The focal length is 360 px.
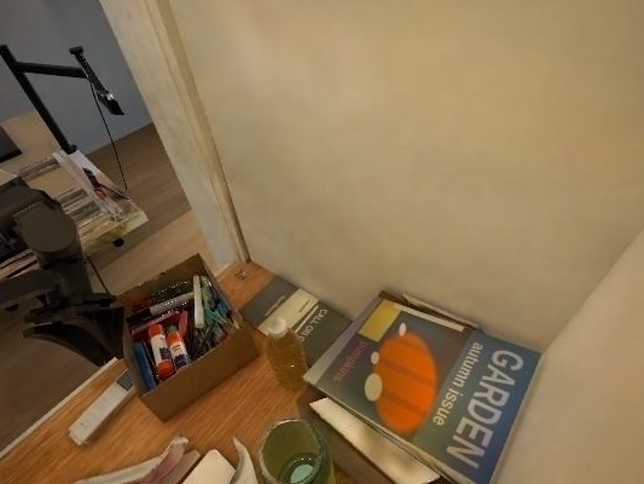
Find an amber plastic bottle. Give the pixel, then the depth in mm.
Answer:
(285, 374), 579 mm

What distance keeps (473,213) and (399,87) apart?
15.6cm

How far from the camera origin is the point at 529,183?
33.6cm

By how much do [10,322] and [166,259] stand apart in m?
0.762

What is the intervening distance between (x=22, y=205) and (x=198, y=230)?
5.258 feet

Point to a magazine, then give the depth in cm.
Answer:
(442,381), 43.7 cm

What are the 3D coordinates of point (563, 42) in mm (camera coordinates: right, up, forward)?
(173, 142, 259)

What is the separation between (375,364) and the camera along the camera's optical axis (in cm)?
47.4

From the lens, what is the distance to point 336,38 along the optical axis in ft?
1.197

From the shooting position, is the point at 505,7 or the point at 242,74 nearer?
the point at 505,7

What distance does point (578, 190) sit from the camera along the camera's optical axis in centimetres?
31.4

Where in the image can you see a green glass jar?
(291, 438)

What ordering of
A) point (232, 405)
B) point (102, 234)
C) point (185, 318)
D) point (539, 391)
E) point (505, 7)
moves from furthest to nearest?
point (102, 234), point (185, 318), point (232, 405), point (539, 391), point (505, 7)

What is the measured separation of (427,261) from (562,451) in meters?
0.287

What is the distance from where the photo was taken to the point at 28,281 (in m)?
0.414

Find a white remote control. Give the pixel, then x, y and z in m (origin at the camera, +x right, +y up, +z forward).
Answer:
(94, 416), at (-0.397, -0.305, 0.611)

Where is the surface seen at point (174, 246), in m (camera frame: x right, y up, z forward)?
(-0.833, -0.024, 1.985)

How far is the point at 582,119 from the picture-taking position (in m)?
0.280

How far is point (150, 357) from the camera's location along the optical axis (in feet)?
2.158

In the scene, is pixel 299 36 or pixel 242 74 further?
pixel 242 74

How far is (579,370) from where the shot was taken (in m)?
0.268
